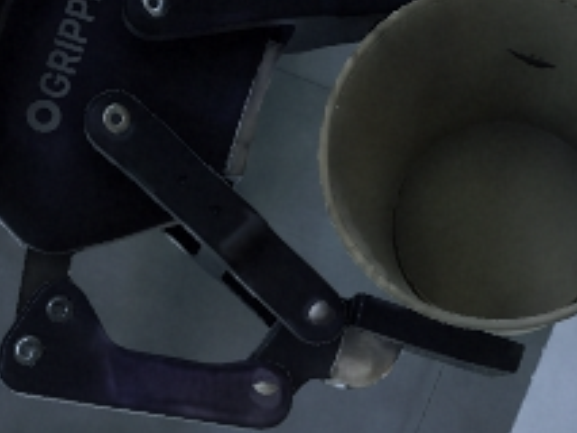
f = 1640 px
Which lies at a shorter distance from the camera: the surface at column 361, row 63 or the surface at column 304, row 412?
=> The surface at column 361, row 63
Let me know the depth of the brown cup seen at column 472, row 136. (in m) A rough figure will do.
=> 0.38 meters
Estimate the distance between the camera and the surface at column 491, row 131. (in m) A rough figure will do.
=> 0.38 meters
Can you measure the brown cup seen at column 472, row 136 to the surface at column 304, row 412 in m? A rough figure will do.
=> 0.99 meters
